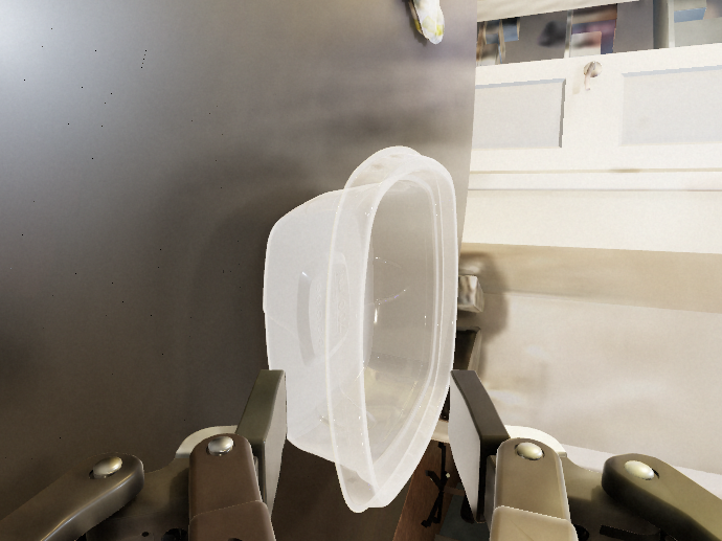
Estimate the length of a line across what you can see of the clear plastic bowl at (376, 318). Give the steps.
Real size ≈ 15.2 cm
Opposite edges: (353, 511), (364, 161)
Apparent size = √((364 - 353)² + (511 - 161)²) = 350 px
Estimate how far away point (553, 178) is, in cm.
178.3
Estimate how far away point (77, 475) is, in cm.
8.9
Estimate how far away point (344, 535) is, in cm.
33.1
